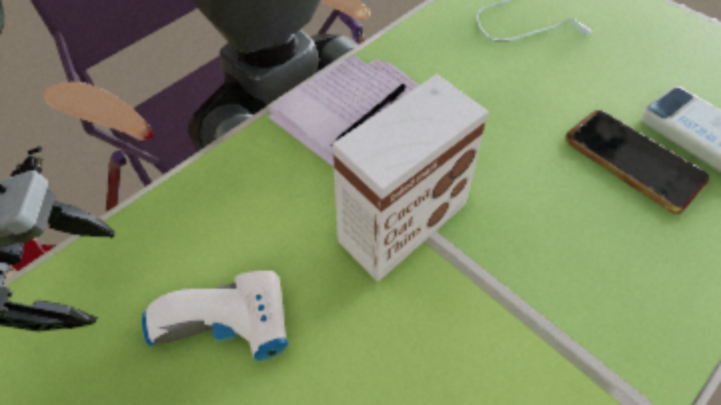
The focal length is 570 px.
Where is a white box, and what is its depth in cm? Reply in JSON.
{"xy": [425, 139], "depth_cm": 52.9}
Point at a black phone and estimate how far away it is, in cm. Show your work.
Pixel: (667, 177)
Opposite edges: (580, 122), (694, 196)
Span in the image = √((694 - 580)² + (196 - 122)²) = 136 px
Physical span ≈ 16.2 cm
Depth = focal length × physical span / span in the image = 570 × 16.2 / 136 = 67.9 cm
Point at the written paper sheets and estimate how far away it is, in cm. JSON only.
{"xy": [305, 107], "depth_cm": 79.0}
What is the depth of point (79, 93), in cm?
92.4
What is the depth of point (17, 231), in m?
0.41
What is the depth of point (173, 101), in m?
1.26
